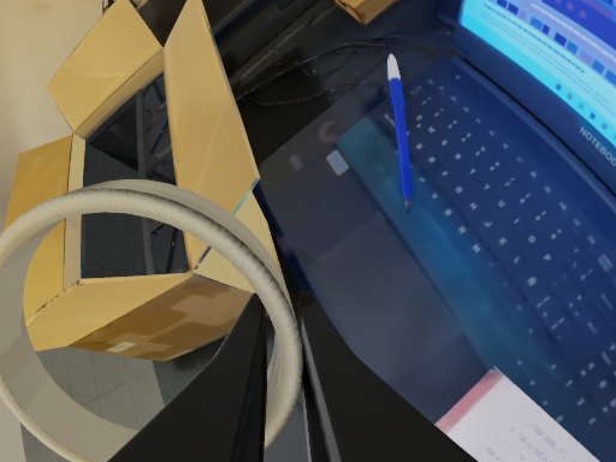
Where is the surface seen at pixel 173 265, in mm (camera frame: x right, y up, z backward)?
(-105, -28, -308)

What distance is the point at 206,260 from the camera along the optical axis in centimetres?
29.0

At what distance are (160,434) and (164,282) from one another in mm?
214

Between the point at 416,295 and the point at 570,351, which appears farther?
the point at 416,295

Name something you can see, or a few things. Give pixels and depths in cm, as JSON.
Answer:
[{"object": "cream tape roll", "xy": [12, 379], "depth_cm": 8.8}, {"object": "blue pen", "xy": [397, 101], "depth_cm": 34.0}]

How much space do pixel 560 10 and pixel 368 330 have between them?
0.276 meters

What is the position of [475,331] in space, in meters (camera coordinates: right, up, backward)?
(0.117, -0.070, -0.263)

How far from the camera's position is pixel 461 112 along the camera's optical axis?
1.045 feet

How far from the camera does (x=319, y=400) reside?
6.6cm

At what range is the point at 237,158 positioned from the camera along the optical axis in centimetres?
23.1

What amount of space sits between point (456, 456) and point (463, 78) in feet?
1.132

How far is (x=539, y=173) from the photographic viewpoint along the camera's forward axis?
0.890 ft

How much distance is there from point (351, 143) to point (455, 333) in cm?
18.9

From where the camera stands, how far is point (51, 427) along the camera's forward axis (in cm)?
9.3

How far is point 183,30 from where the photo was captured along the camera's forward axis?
35.2 cm

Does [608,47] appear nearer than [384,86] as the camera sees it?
Yes

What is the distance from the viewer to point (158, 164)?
0.364m

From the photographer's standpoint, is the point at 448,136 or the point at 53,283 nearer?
the point at 448,136
